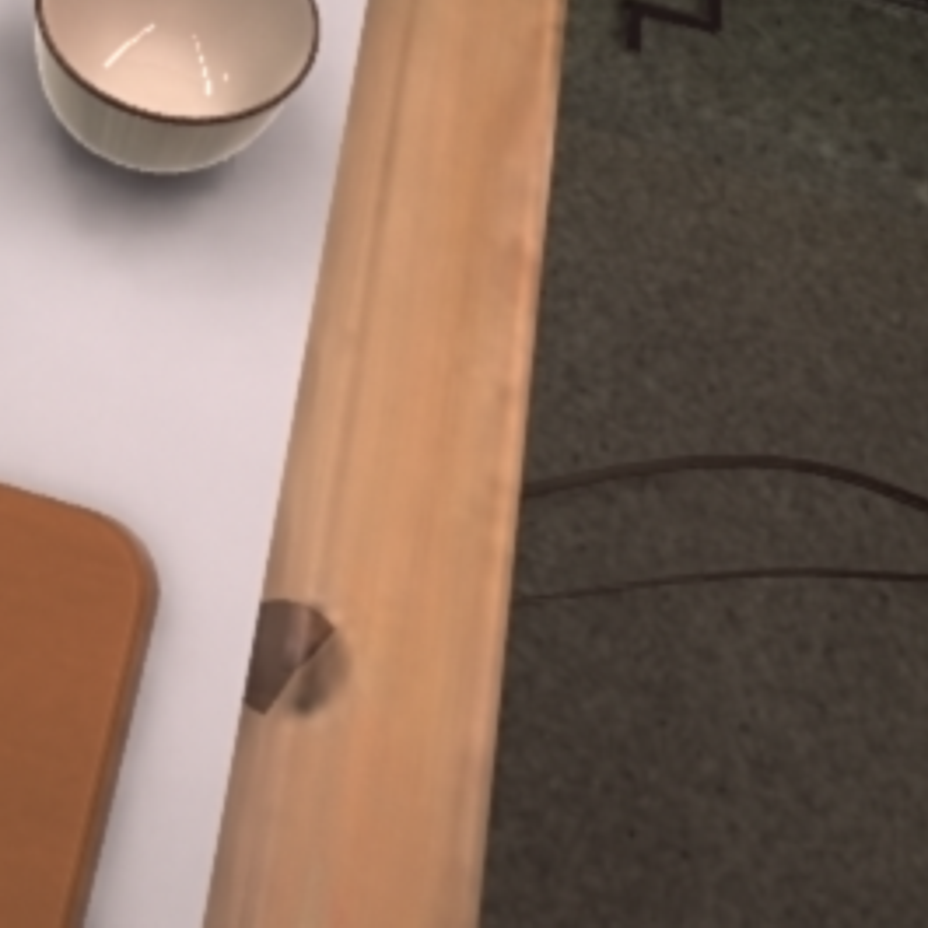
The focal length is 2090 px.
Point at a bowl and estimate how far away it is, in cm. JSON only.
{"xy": [162, 47], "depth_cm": 89.3}
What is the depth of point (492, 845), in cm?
144.6
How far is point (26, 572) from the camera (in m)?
0.738
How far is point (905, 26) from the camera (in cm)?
197.9
